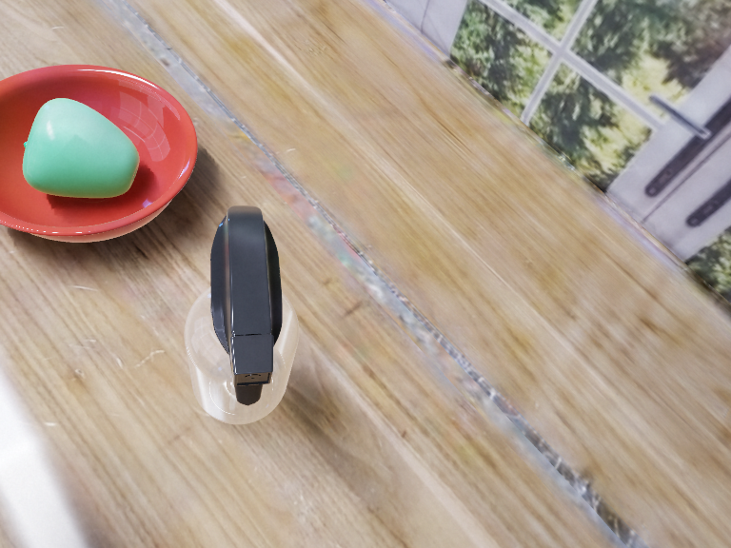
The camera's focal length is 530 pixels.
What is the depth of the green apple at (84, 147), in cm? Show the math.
Actual size ≈ 6.5 cm
Edge pixels: (63, 196), (99, 114)
Size in the image = √((99 − 63)² + (196 − 114)²) = 90 px
Distance = focal length × actual size ÷ size in the image = 530 × 6.5 ÷ 90 = 38.3 cm
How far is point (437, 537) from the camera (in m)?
0.345
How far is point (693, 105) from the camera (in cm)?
44.1
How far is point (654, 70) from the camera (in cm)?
45.1
